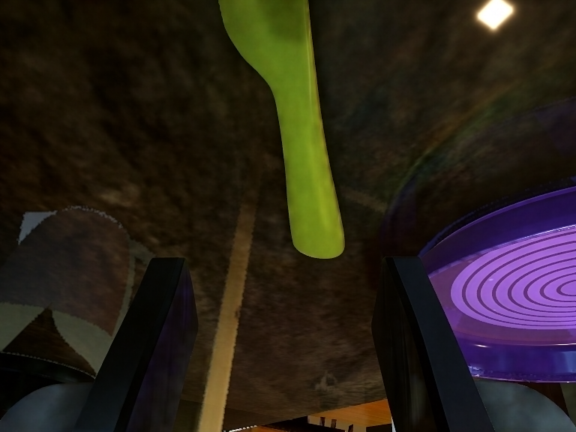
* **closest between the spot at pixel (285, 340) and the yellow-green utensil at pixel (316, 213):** the yellow-green utensil at pixel (316, 213)
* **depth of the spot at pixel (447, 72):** 11 cm
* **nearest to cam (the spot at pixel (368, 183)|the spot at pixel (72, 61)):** the spot at pixel (72, 61)
